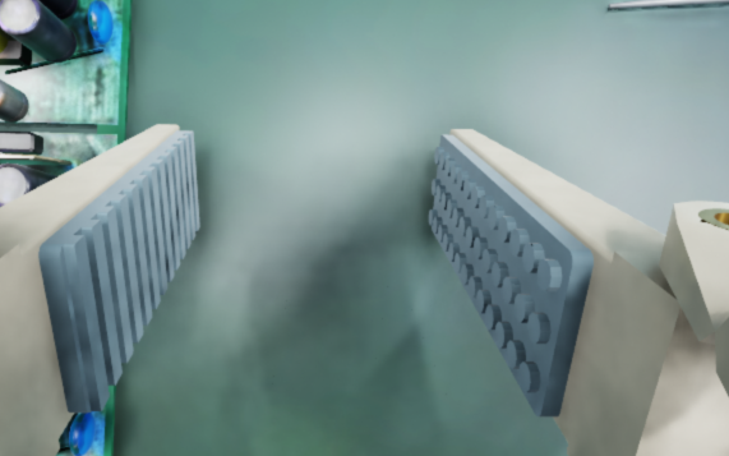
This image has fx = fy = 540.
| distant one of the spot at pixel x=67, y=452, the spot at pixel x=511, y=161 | spot at pixel x=67, y=452 |
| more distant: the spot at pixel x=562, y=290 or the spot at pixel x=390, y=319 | spot at pixel x=390, y=319 |
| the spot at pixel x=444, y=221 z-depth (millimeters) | 97 |
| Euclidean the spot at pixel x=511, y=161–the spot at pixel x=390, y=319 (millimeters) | 44 |
